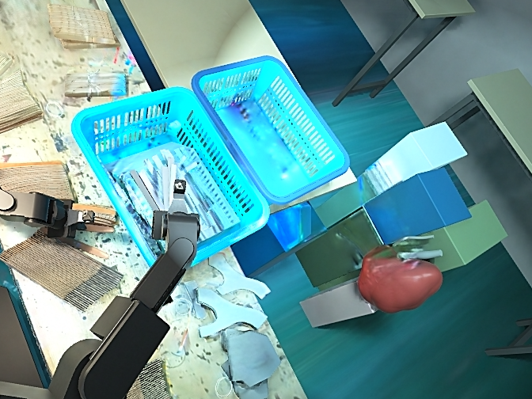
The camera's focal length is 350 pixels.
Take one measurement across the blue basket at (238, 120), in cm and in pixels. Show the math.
Physical size ≈ 51.0 cm
Edge pixels: (231, 63), (314, 189)
Size in pixels = √((314 − 231)² + (189 − 63)²) = 151 px
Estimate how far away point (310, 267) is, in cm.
226.8
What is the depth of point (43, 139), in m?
1.071
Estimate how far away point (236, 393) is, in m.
0.991
